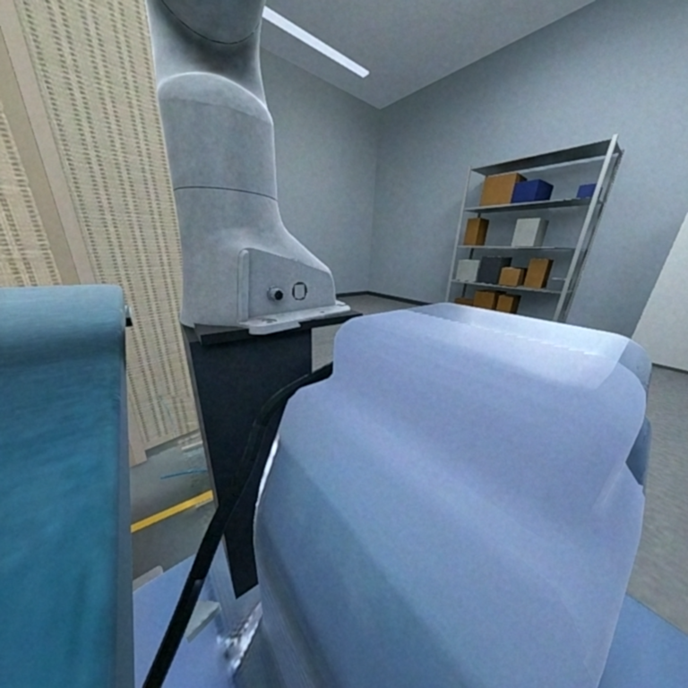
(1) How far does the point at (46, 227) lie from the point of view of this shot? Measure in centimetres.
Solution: 71.0
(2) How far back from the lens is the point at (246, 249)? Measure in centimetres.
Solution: 26.5
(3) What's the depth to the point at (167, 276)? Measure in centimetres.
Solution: 94.0
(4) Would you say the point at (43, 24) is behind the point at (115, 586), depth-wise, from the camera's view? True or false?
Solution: True.
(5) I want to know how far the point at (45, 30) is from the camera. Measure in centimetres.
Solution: 63.0
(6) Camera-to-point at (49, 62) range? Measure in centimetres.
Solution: 64.6
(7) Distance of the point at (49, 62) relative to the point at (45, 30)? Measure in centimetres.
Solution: 6.2
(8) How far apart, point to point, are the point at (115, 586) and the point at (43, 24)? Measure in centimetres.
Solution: 121.4
